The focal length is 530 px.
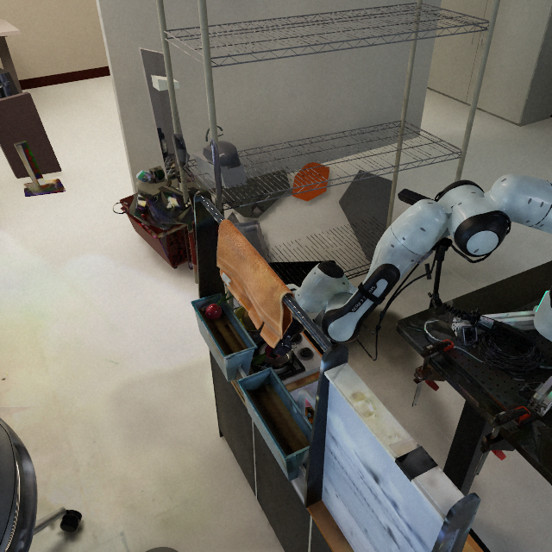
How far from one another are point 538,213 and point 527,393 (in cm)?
46.6

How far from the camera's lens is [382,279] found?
126.3 centimetres

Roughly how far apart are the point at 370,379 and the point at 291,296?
1.348m

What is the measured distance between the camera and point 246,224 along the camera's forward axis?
326.1 cm

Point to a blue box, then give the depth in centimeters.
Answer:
(291, 425), 130.7 centimeters

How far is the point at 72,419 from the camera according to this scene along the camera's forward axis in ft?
7.145

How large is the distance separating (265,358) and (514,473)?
1122mm

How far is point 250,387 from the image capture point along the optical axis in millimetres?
1392

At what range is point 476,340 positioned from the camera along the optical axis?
58.71 inches

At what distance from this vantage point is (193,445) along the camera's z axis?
2076 millimetres

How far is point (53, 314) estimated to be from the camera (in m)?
2.691

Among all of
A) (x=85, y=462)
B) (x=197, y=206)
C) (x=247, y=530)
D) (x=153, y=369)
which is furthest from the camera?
(x=153, y=369)

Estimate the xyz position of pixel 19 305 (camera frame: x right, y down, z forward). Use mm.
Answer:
(-1328, 154, 2746)

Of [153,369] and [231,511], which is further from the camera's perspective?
[153,369]

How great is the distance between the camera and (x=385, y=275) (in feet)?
4.120

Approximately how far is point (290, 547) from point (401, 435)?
36.89 inches

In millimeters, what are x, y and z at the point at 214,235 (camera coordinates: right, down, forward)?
(-180, -119, 1545)

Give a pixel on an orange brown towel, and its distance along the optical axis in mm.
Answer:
(249, 268), 1228 mm

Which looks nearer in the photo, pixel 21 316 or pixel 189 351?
pixel 189 351
